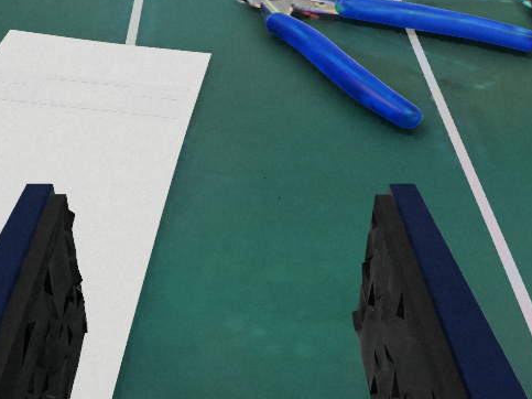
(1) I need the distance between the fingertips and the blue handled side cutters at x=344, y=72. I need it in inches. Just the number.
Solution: 7.2
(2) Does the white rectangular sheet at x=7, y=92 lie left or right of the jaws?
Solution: left
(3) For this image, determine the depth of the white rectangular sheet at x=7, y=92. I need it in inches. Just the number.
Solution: 10.6
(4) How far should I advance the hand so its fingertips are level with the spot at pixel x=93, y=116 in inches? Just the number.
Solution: 6.1
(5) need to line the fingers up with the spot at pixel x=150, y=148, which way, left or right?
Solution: left
